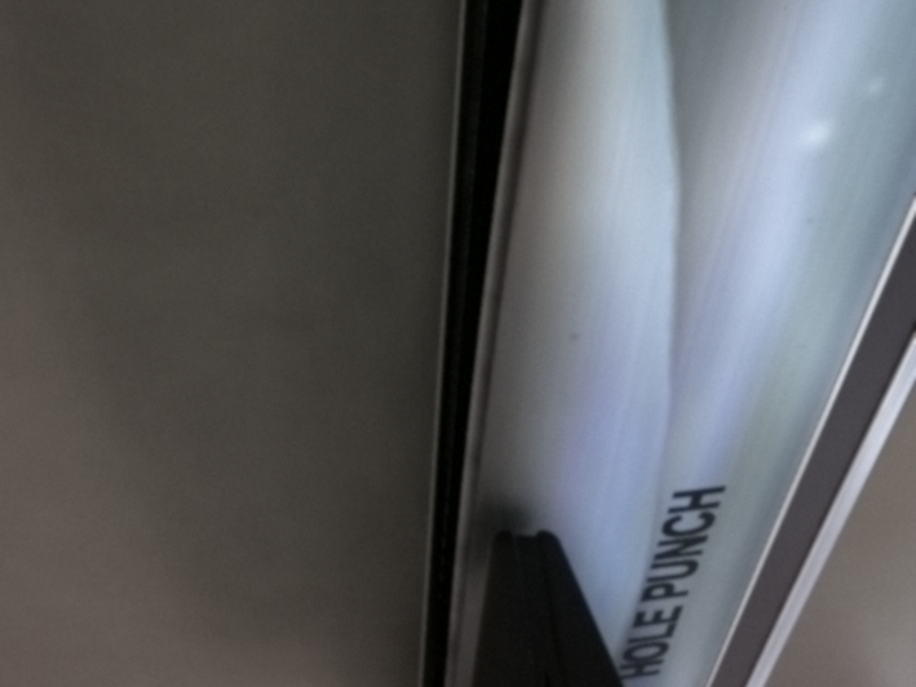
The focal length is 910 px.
- In the gripper's camera frame: up or down to point at the point at <412, 590>? Reply in plain English.
- Down in the wrist-cam view.
- How much farther forward along the approach axis is the point at <885, 528> than the fingertips? Reply in plain English.
- Approx. 6.0 cm.
- how far away is the point at <412, 590> from the camera in this shot
Reply in plain English.
- The camera is 17.5 cm from the point at <412, 590>.
